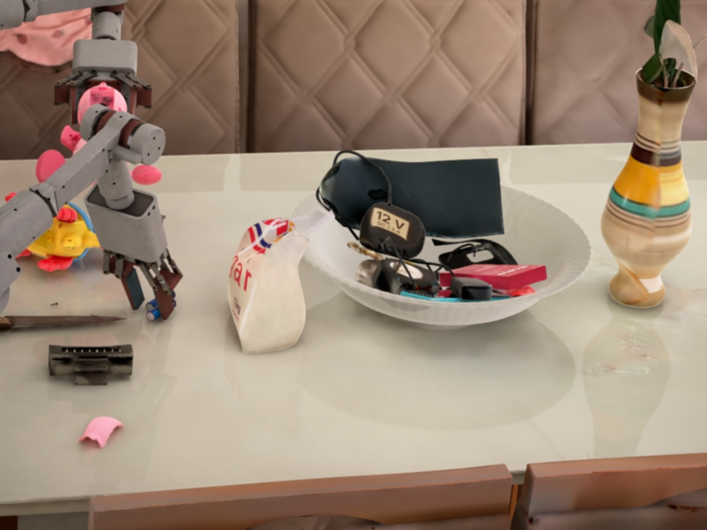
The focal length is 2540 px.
Find the distance between the white sugar bag at 267,310 and the camera. Use a full sentence.
=> In camera coordinates, the white sugar bag at 267,310 has a depth of 10.2 feet.
What depth does the camera see the knife at 53,320 at? Use a full sentence.
=> From the lens, the knife at 53,320 is about 10.3 feet away.
Let me know the depth of the striped vase at 657,223. Use a full sentence.
=> The z-distance from the camera to the striped vase at 657,223 is 10.6 feet.
Tell me the depth offset from the spot at 25,239 to the spot at 333,184. Use a full sentence.
=> The distance from the camera to the spot at 333,184 exceeds that to the spot at 25,239 by 1.8 feet.
Which sits in front relative to the camera, the spot at 130,5 or the spot at 674,76? Use a full sentence.
=> Comparing the spot at 130,5 and the spot at 674,76, the smaller distance from the camera belongs to the spot at 674,76.
Could you estimate how far the spot at 146,267 is from the camera? Use a full sentence.
=> In camera coordinates, the spot at 146,267 has a depth of 10.1 feet.
